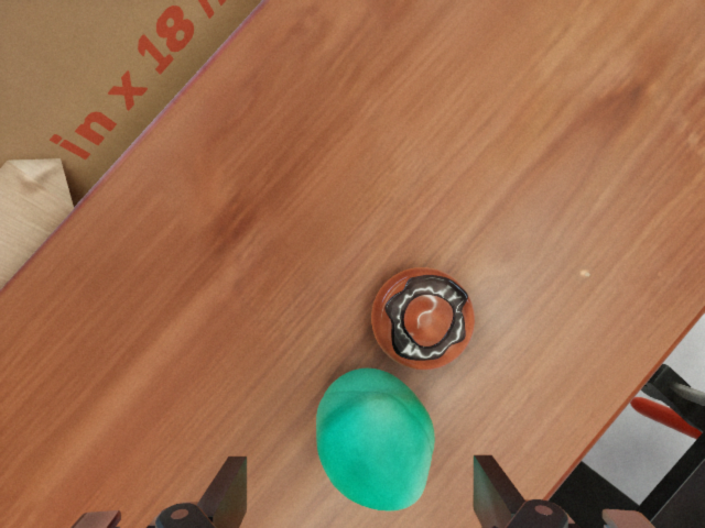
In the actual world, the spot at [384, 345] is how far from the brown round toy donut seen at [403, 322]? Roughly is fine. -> approx. 2 cm
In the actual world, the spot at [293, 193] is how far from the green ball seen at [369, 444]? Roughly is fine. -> approx. 15 cm
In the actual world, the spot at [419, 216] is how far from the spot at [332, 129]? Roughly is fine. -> approx. 8 cm
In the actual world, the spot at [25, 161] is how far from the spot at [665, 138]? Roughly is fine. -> approx. 39 cm
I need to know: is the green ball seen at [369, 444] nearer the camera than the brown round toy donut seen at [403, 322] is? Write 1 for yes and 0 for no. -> 1
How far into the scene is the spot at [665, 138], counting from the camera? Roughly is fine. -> approx. 26 cm
